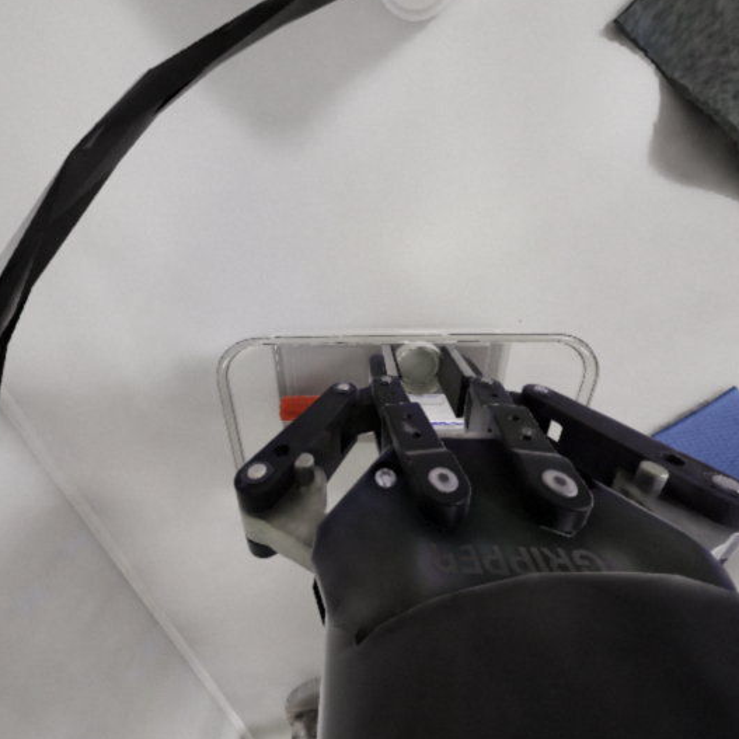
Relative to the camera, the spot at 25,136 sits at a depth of 113 millimeters.
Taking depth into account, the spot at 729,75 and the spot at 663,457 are 164 millimeters apart.
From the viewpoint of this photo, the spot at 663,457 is 94 millimeters away.
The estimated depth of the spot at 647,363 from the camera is 194 millimeters.
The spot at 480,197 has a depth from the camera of 141 millimeters.
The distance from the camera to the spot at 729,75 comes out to 118 millimeters.
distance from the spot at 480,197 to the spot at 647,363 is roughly 149 millimeters
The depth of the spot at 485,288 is 165 millimeters.
